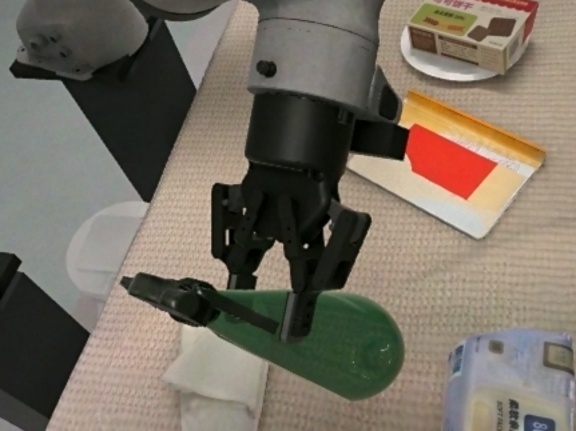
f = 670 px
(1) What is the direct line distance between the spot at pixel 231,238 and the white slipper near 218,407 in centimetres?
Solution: 25.9 centimetres
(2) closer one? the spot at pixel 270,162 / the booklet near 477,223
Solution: The spot at pixel 270,162
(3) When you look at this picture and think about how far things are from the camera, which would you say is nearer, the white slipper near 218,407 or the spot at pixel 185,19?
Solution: The spot at pixel 185,19
